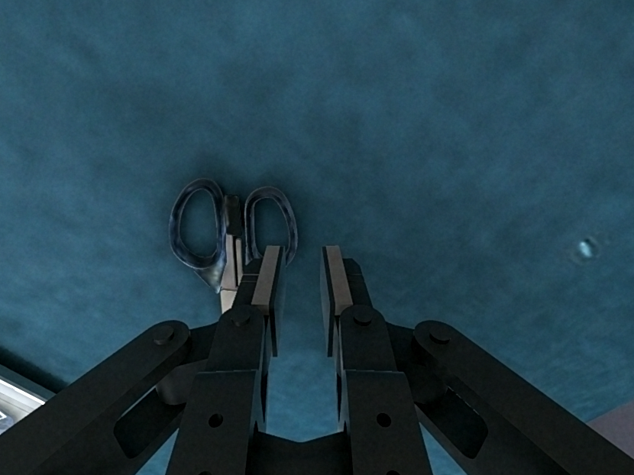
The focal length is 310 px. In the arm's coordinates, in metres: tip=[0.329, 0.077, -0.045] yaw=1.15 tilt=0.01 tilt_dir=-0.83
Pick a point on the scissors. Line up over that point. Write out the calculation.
Scissors: pixel (215, 279)
Where the gripper would land: (303, 223)
Gap right in the image ≈ -0.048 m
Gap up in the image ≈ -0.029 m
Image right, in the arm's axes = (cos(yaw), sin(yaw)) = (cos(1.15), sin(1.15)) = (0.408, 0.913)
Image up, in the arm's axes = (-sin(yaw), cos(yaw)) = (-0.913, 0.408)
Move = gap right * image right + gap up * image up = -0.048 * (0.408, 0.913) + (-0.029) * (-0.913, 0.408) = (0.007, -0.056) m
Target = tip + move = (0.329, 0.077) + (0.007, -0.056) = (0.336, 0.021) m
Distance to move = sqrt(0.007^2 + (-0.056)^2) = 0.056 m
Already lined up (within 0.02 m)? 0.056 >= 0.02, so no
